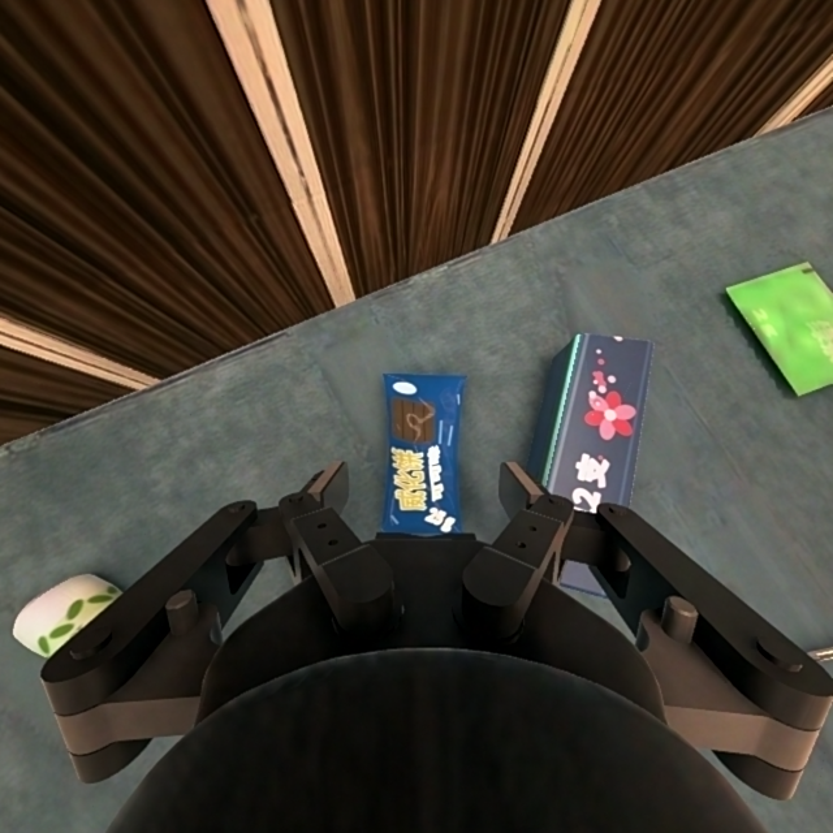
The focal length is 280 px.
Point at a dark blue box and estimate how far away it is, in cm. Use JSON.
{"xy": [551, 384], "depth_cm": 20.7}
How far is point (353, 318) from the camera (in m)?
0.235
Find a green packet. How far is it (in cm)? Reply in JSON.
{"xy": [801, 329], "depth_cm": 21.8}
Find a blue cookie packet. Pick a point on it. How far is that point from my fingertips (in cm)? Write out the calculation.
Where the fingertips would meet: at (423, 477), depth ≈ 15.4 cm
Blue cookie packet: at (411, 453), depth ≈ 17.4 cm
Forward = object depth - fingertip depth = 17.4 - 15.4 = 2.0 cm
Right of the fingertips ≈ -0.7 cm
Down from the fingertips ≈ -0.9 cm
Distance = √(forward² + right² + down²) = √(2.0² + (-0.7)² + (-0.9)²) = 2.3 cm
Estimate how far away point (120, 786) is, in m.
0.169
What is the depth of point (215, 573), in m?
0.077
